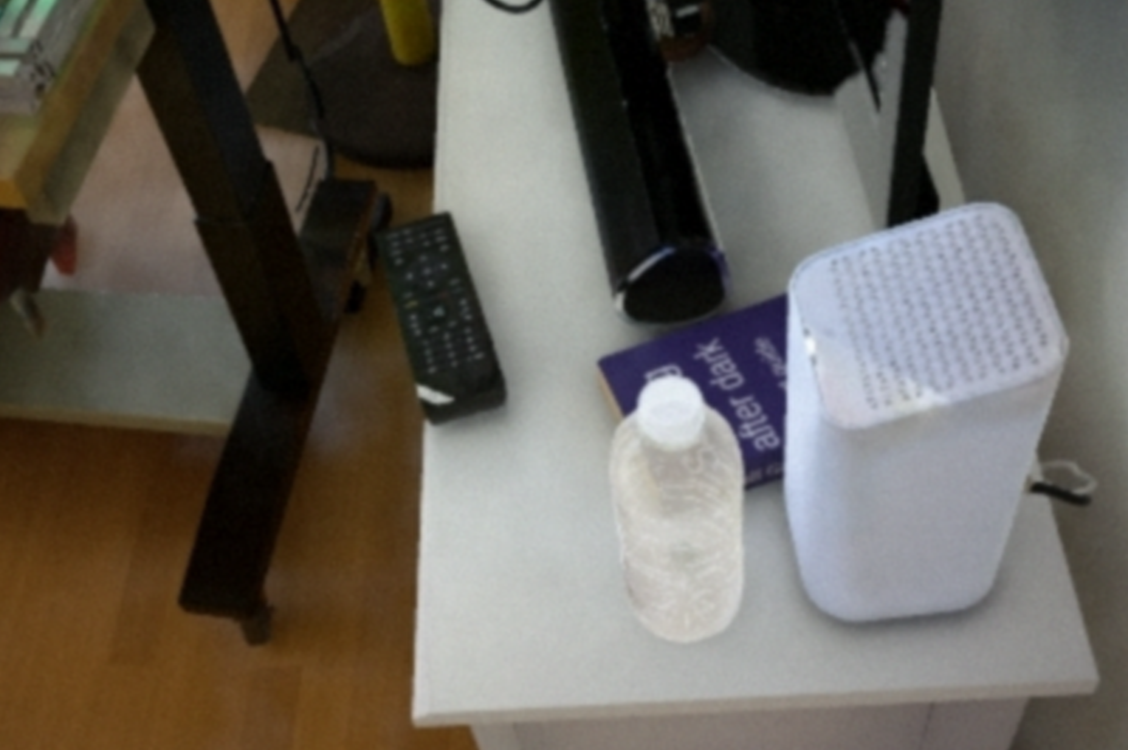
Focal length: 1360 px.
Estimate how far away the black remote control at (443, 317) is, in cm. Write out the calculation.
Physical size: about 5.5 cm
Opposite edges: (400, 330), (481, 307)
Size in the image = sqrt((481 - 400)^2 + (330 - 307)^2) = 84 px
Depth = focal length * physical size / size in the image = 1360 * 5.5 / 84 = 89.0 cm
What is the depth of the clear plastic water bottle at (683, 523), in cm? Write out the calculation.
Physical size: about 6.0 cm
Opposite edges: (617, 529), (741, 519)
Size in the image = sqrt((741 - 617)^2 + (529 - 519)^2) = 124 px
Depth = focal length * physical size / size in the image = 1360 * 6.0 / 124 = 65.8 cm
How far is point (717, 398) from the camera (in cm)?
80.8
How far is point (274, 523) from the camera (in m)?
1.489
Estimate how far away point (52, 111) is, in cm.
96.2
